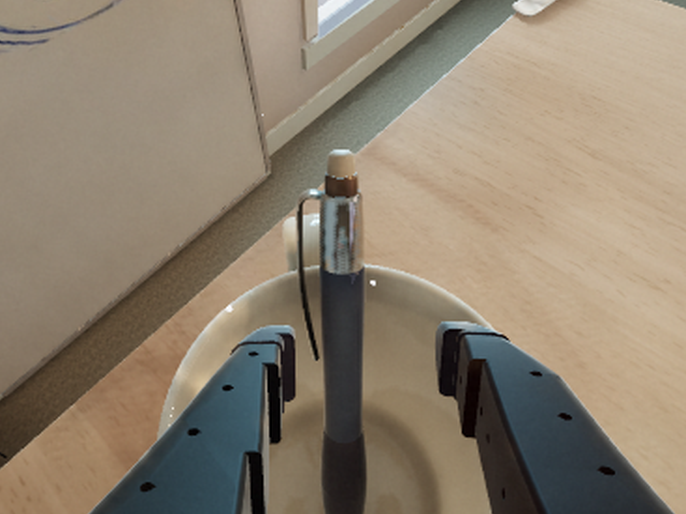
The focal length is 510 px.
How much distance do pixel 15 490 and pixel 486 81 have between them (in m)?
0.315

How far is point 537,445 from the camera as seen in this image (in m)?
0.067

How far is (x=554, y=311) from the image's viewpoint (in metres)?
0.233

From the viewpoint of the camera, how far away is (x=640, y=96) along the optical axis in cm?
31.0

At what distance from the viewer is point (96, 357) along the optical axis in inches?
44.89

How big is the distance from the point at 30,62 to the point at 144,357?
75.4 centimetres

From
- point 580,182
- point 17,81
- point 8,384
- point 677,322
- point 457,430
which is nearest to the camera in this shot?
point 457,430

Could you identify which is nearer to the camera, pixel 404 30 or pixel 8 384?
pixel 8 384

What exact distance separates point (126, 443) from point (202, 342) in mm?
110

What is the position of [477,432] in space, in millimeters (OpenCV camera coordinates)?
(21, 28, 89)

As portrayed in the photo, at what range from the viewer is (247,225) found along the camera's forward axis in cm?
134.6

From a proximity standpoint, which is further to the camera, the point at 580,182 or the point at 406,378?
the point at 580,182

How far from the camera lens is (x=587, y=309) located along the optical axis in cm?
23.4

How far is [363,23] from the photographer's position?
1462 millimetres

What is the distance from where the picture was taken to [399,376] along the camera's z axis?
0.542 ft

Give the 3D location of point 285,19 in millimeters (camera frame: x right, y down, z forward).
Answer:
(-147, -592, 1203)

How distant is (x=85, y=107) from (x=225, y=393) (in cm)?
94.9
